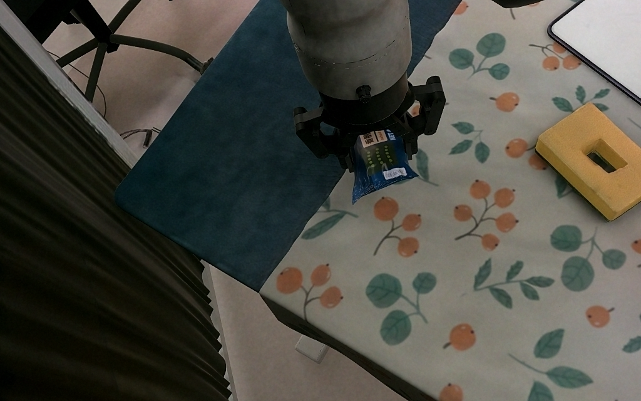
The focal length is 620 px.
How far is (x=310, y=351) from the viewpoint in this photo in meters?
1.36

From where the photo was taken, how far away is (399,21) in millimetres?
427

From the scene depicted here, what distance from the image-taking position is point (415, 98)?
0.55m

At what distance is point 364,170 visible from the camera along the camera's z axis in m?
0.60

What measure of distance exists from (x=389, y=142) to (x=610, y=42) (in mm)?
305

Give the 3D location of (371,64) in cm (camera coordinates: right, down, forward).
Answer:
(3.6, -9.6, 43.7)

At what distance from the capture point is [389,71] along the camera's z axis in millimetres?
453

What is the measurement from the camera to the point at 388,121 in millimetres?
547

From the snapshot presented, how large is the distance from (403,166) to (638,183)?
231 millimetres

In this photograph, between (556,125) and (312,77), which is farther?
(556,125)

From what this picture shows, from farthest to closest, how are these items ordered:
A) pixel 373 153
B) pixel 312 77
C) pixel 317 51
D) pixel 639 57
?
1. pixel 639 57
2. pixel 373 153
3. pixel 312 77
4. pixel 317 51

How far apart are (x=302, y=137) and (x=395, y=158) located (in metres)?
0.10

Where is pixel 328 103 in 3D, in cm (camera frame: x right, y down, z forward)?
(0.6, -7.9, 50.7)

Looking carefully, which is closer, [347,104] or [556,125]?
[347,104]

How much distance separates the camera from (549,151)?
0.65 metres

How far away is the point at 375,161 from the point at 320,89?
0.477 ft

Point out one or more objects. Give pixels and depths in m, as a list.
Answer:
- yellow sponge (565,153): 0.636 m

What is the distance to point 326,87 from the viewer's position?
0.47m
